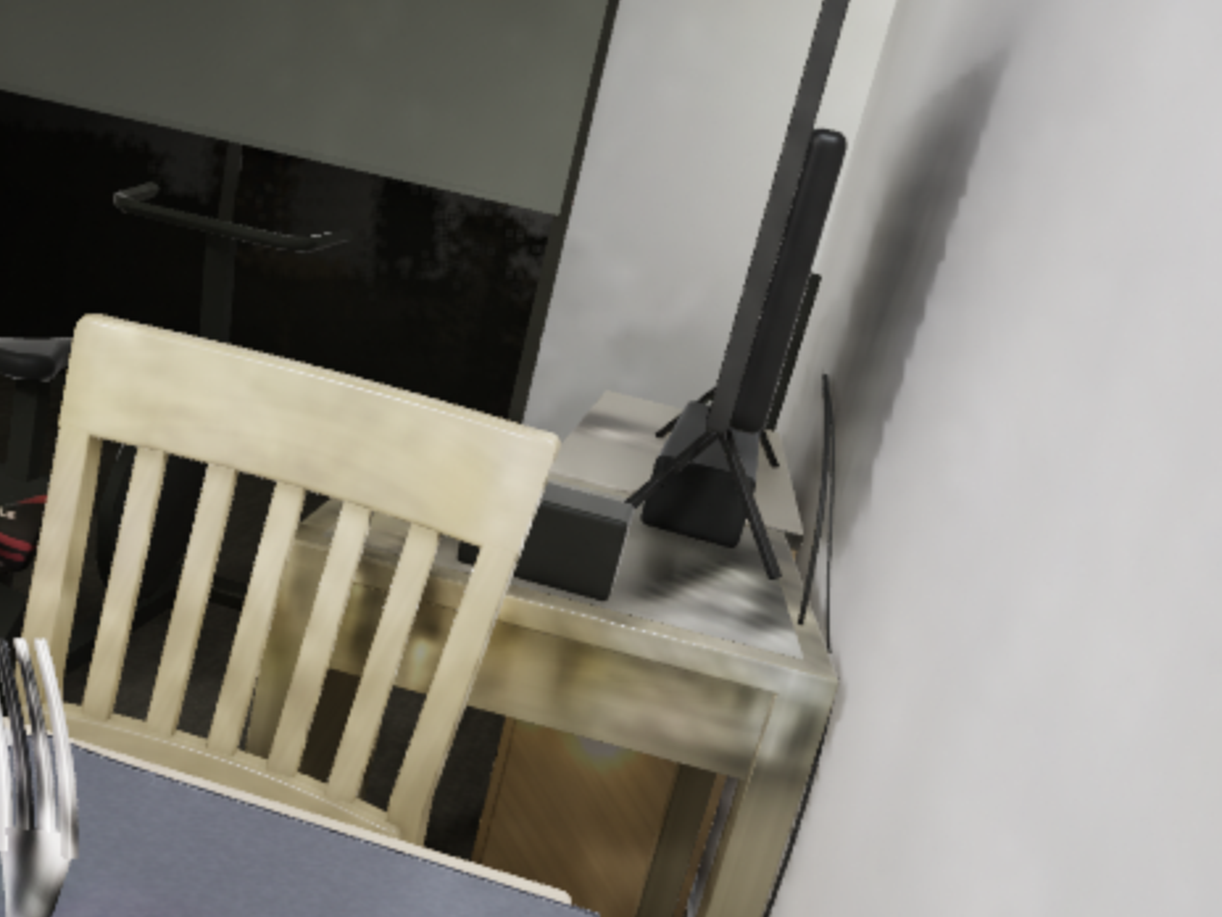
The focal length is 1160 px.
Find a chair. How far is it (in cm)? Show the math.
Position in the image: (288, 407)
Endpoints: (45, 504), (489, 640)
Span in the image = sqrt((489 - 45)^2 + (640 - 504)^2) = 464 px
Physical span: about 40.3 cm
Depth = focal length * physical span / span in the image = 1160 * 40.3 / 464 = 100.8 cm
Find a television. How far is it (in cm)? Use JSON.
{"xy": [754, 388], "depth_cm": 116.1}
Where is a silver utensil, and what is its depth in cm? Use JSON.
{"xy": [43, 873], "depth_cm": 23.6}
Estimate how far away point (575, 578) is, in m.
1.08
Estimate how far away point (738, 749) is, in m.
1.07
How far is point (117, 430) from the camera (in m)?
0.99
